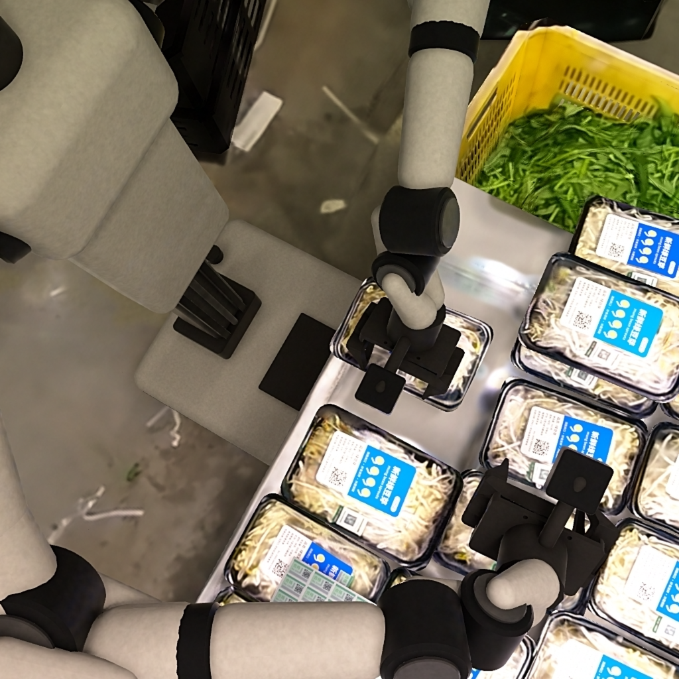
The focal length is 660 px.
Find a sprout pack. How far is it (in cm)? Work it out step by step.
Position in the image: (398, 524)
Opposite edges: (299, 446), (445, 526)
Size in the image = sqrt((445 - 299)^2 + (526 - 446)^2) = 166 px
Real size: about 18.5 cm
Depth = focal length * real size / size in the image = 660 * 18.5 / 166 = 73.6 cm
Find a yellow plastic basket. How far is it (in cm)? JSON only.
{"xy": [531, 71], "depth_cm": 130.7}
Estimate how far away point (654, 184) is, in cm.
122.9
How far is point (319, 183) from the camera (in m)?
1.78
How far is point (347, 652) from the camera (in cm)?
45.3
